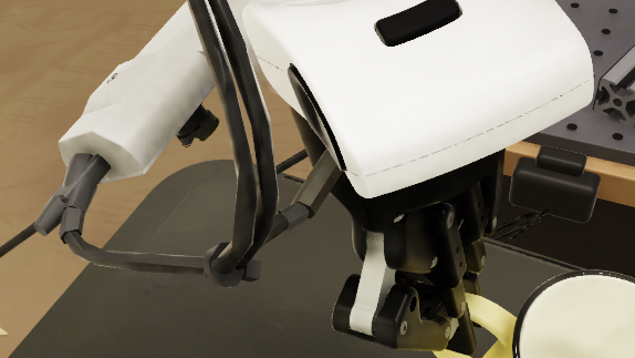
(1) Tell me if the spot at 399,31 is beyond 8.1 centimetres from the camera.
Solution: yes
(2) how about the spot at 300,111, is it farther than 35 centimetres from the camera
Solution: no
(3) In this picture, how far from the camera is the spot at 341,308, in centimetres? Just the number.
Solution: 28.4
(4) Of the spot at 267,349 and the spot at 123,135, which is a longer way from the camera?
Solution: spot at 267,349
(5) Depth estimate for the spot at 600,154, please. Use centimetres. Just the number.
Solution: 53.6
(6) Calculate the distance from the spot at 520,161 to the spot at 341,308. Use centimetres. Just the number.
Solution: 30.4
